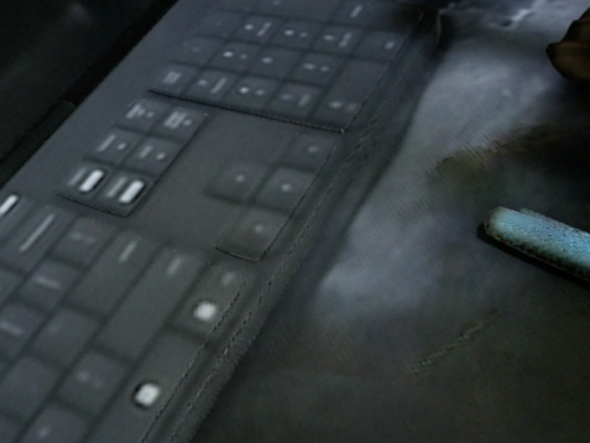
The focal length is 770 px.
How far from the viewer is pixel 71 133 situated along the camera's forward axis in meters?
0.324

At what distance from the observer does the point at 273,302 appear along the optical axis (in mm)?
257

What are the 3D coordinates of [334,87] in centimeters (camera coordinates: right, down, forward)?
(1.6, -5.3, 30.7)

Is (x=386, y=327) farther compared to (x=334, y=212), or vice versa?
(x=334, y=212)

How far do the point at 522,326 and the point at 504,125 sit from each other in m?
0.089

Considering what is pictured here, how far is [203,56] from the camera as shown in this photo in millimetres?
339

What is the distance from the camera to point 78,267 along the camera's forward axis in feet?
0.882

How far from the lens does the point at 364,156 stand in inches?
11.57

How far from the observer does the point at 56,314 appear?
0.256m

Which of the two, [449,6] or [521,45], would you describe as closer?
[521,45]

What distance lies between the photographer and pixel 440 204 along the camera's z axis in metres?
0.272

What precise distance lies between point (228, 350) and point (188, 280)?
0.100 ft

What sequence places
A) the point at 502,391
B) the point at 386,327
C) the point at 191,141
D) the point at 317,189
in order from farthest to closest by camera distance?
1. the point at 191,141
2. the point at 317,189
3. the point at 386,327
4. the point at 502,391

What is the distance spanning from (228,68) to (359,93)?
0.062 meters

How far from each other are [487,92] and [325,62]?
6.6 cm

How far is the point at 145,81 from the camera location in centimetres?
33.9

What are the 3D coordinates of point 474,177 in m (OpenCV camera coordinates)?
(0.063, -0.016, 0.277)
